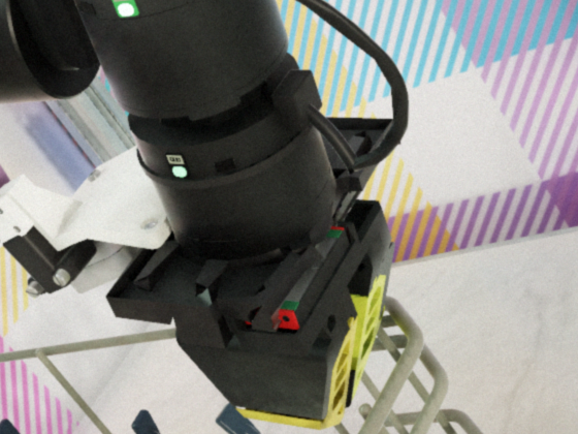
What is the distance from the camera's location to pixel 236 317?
1.406ft

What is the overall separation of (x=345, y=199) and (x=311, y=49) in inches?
18.00

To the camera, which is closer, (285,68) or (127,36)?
(127,36)

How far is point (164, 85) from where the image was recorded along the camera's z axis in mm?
402

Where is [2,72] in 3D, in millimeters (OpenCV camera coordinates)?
(-87, -44, 419)

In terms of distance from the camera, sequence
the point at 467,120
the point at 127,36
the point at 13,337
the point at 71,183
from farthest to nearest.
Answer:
the point at 71,183, the point at 13,337, the point at 467,120, the point at 127,36

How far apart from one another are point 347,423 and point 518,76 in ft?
0.792

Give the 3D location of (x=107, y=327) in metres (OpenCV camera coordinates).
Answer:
(-0.132, 0.080, 1.007)

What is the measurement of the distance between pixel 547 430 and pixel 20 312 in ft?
1.397

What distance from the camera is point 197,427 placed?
2.802 feet

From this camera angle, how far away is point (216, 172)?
420mm

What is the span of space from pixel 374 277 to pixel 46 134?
22.51 inches

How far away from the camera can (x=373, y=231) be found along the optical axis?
1.522 feet

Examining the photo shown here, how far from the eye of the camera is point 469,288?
80.5cm

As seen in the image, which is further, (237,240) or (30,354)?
(30,354)

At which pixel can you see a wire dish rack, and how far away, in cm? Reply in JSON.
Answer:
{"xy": [418, 431], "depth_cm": 47.6}

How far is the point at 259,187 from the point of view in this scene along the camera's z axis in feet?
1.395

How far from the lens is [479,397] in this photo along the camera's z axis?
28.19 inches
